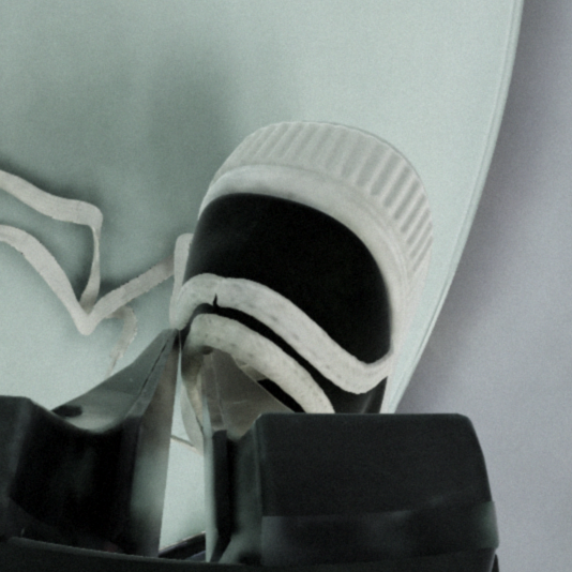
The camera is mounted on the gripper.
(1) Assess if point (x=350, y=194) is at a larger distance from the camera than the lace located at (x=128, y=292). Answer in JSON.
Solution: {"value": false}
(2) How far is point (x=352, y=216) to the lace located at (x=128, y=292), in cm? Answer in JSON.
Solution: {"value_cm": 13.9}
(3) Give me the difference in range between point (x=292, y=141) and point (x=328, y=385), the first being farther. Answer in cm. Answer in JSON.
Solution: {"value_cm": 2.4}
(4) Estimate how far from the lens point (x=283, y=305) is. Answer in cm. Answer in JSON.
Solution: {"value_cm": 9.4}
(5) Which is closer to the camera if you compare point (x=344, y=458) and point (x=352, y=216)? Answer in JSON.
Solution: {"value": "point (x=344, y=458)"}
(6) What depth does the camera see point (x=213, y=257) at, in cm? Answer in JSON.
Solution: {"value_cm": 10.2}
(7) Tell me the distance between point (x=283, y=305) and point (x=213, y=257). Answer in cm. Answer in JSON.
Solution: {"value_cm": 2.1}
